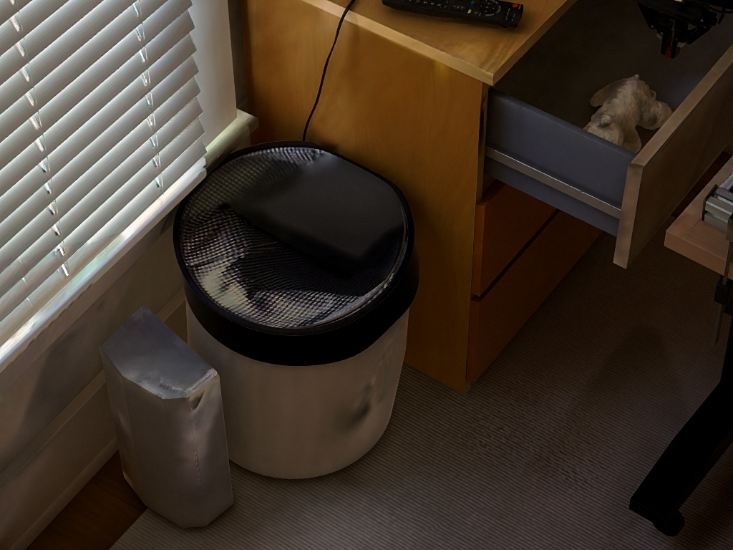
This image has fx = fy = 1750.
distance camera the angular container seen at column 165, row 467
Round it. 9 feet
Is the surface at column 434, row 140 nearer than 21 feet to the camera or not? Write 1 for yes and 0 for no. 1
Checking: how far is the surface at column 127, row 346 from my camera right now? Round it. 9 feet
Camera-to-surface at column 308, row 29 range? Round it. 9 feet
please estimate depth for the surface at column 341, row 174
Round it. 9 feet
